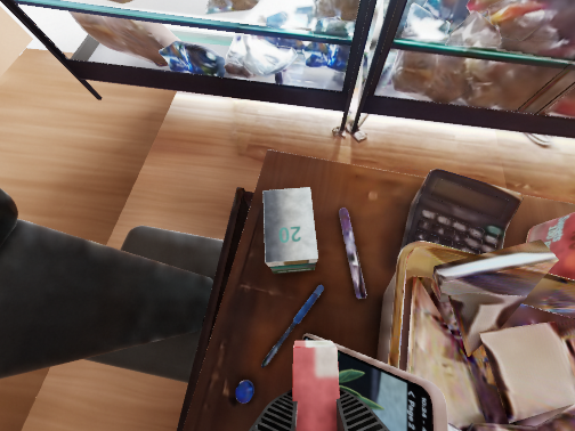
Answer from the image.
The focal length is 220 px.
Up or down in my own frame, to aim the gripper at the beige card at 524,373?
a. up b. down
b
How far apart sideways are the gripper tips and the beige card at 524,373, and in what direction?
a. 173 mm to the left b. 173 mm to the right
b
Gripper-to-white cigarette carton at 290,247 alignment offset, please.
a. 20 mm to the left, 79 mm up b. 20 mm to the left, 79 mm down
a
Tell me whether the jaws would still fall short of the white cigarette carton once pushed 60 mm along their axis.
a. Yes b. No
a
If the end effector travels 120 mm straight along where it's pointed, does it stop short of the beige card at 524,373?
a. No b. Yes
a
